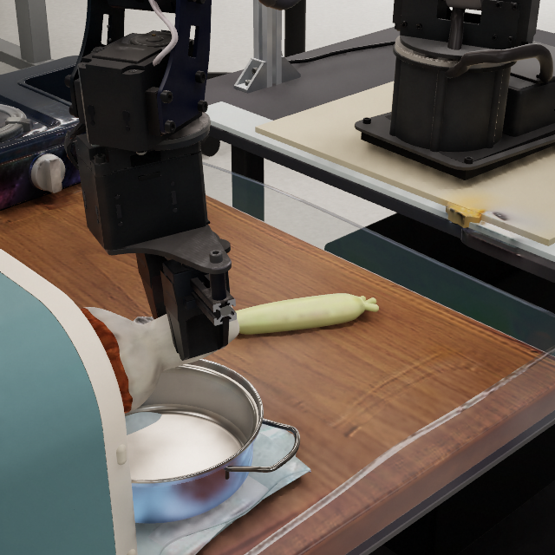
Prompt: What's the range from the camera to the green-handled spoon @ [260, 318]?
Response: 64.2 cm

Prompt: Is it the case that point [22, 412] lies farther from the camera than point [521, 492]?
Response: nope

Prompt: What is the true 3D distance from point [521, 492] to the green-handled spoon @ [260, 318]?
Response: 71.4 cm

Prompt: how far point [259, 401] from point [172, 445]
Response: 5.3 cm

